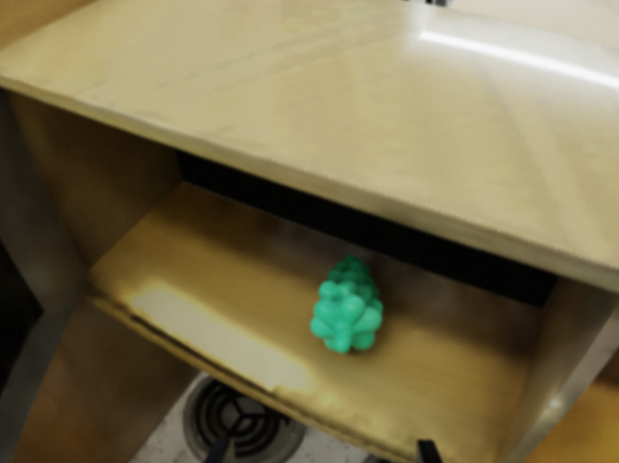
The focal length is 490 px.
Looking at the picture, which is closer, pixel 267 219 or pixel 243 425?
pixel 267 219

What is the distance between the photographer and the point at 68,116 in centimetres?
28.6

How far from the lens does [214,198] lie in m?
0.40

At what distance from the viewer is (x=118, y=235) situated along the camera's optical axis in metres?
0.37

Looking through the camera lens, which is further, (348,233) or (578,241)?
(348,233)

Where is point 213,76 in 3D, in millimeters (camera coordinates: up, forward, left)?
(59, 181, 38)

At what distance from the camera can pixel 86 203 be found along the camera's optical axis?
1.068 feet

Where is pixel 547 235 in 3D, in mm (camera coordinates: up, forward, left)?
(-2, 114, -59)

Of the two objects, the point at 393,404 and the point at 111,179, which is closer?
the point at 393,404

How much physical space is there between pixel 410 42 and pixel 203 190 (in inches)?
9.95

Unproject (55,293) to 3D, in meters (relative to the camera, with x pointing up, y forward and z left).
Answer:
(-0.043, 0.293, 0.165)

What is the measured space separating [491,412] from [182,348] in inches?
7.44

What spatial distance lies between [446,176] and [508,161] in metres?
0.02

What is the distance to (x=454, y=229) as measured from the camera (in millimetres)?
123

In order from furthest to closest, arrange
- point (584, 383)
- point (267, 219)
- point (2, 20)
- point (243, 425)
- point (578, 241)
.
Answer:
point (243, 425), point (267, 219), point (2, 20), point (584, 383), point (578, 241)

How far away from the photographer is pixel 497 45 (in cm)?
19.5

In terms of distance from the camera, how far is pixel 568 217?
118 mm

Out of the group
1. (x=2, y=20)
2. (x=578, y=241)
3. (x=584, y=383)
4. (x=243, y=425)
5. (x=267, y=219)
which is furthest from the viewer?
(x=243, y=425)

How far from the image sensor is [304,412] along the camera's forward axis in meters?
0.27

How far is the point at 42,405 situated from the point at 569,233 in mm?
384

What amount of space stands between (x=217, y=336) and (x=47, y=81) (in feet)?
0.60

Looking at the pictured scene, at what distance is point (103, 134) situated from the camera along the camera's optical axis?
0.32 metres

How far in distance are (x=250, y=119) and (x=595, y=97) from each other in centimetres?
13.1
